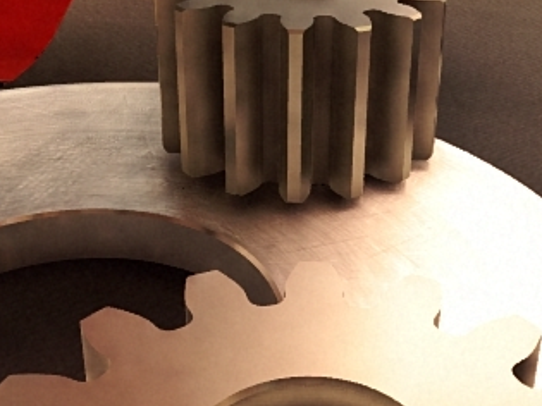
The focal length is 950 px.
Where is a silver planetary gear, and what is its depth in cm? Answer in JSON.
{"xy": [363, 45], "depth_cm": 12.1}
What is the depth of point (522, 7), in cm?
23.5
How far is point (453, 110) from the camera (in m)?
0.180
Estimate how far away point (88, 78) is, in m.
0.188
